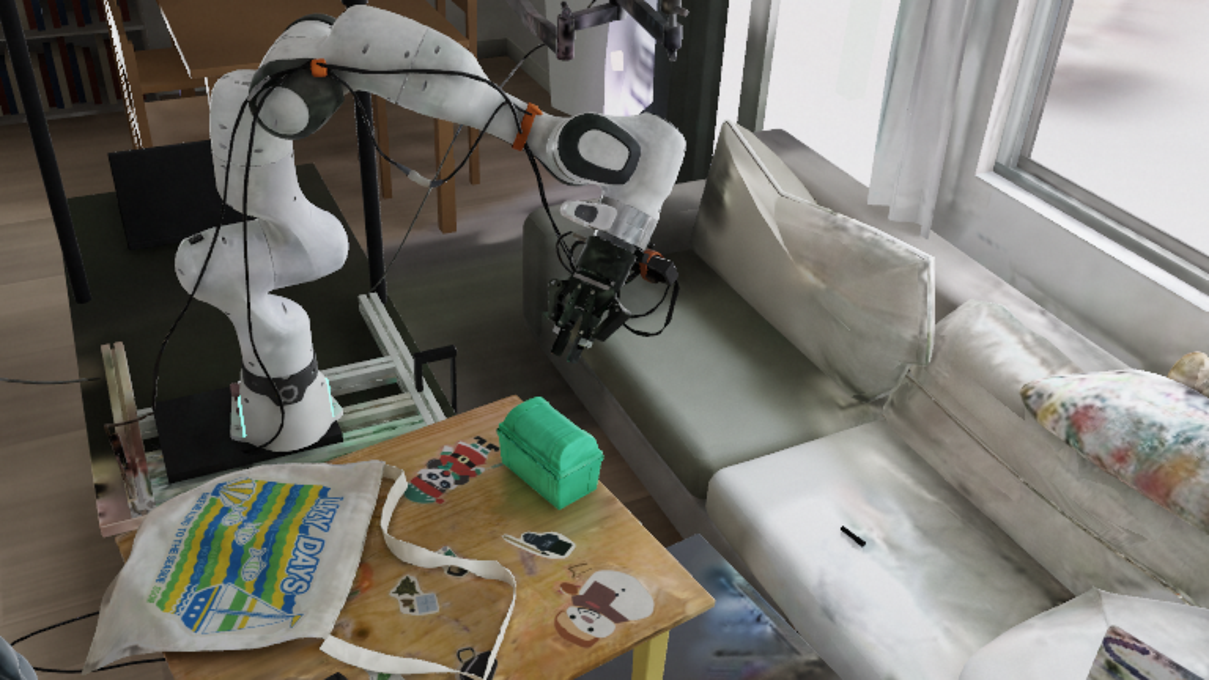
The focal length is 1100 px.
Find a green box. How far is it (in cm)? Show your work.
Position in the image: (536, 422)
Opposite edges: (507, 416), (595, 489)
Span in the image = √((595 − 507)² + (489 − 416)²) = 114 px
Physical span ≈ 15.9 cm
Distance from the camera = focal length × physical span / span in the image = 1100 × 15.9 / 114 = 153.4 cm
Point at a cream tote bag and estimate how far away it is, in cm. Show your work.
Position in the image: (177, 583)
Opposite edges: (124, 566), (508, 570)
Span in the image = √((508 − 124)² + (570 − 566)²) = 384 px
Physical span ≈ 47.4 cm
Distance from the camera = focal length × physical span / span in the image = 1100 × 47.4 / 384 = 135.8 cm
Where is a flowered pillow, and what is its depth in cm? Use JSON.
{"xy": [1156, 425], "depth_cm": 212.2}
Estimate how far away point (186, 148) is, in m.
2.27
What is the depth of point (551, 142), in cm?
153.5
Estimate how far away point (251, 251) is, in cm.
161.8
